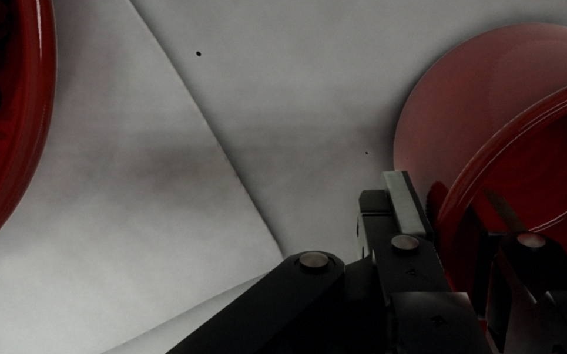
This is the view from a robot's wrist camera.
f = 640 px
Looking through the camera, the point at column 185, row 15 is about 7.8 inches away.
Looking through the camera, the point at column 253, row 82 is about 8.1 inches away.
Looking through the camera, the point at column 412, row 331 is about 3.7 inches away.
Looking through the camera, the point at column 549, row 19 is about 7.8 inches away.
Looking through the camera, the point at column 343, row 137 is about 8.4 inches away.
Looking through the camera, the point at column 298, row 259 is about 4.8 inches away.
